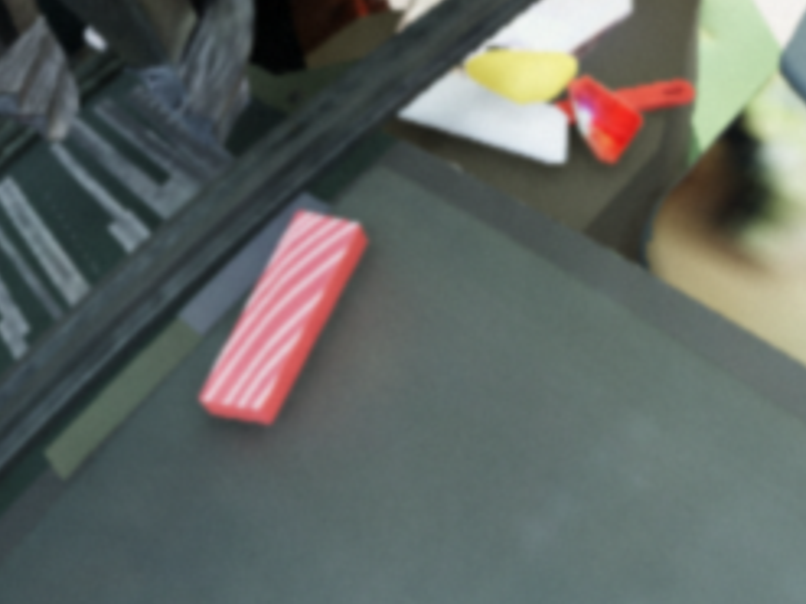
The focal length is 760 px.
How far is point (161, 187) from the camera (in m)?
0.309
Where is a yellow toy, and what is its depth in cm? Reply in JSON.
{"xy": [517, 76], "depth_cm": 58.8}
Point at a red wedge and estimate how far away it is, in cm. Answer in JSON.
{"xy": [618, 128], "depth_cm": 58.3}
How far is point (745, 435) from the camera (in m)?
0.194
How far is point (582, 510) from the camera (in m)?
0.193
